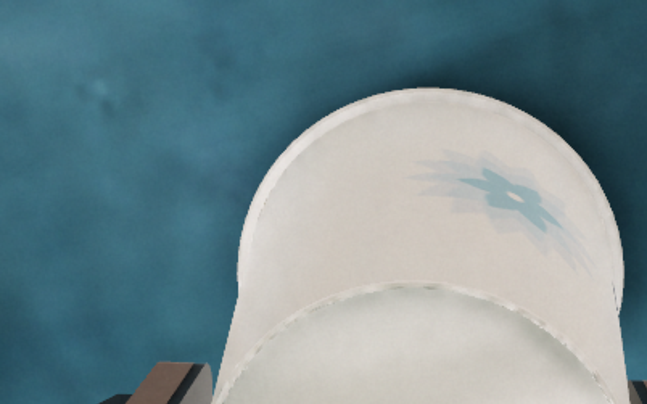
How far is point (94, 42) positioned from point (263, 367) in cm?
9.9

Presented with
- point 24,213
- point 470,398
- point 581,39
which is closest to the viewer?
point 470,398

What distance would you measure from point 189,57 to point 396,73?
4.0cm

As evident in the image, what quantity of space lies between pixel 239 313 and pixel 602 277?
0.182 feet

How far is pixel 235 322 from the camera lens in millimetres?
153

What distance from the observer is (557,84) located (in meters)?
0.20

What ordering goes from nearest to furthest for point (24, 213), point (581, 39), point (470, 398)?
point (470, 398), point (581, 39), point (24, 213)

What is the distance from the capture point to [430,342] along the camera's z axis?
13.1 cm

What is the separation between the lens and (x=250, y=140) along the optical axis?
21.2 cm

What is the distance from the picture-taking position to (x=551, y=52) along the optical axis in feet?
0.66

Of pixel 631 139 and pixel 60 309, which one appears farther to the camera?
pixel 60 309

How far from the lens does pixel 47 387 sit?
0.23 m

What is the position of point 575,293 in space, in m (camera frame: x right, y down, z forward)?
(0.033, 0.012, 0.141)

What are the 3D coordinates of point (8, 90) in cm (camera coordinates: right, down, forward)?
(-6.1, -2.1, 21.6)

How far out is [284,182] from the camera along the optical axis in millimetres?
199

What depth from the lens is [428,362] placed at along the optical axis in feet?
0.43

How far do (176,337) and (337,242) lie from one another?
0.09 meters

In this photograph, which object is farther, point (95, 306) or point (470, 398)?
point (95, 306)

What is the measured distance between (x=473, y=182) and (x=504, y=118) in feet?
0.15

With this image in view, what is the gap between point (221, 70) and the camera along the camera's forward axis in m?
0.21

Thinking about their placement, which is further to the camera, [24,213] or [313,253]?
[24,213]

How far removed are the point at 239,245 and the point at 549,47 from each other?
0.234 ft

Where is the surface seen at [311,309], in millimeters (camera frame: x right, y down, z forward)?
(-1, 12, 127)
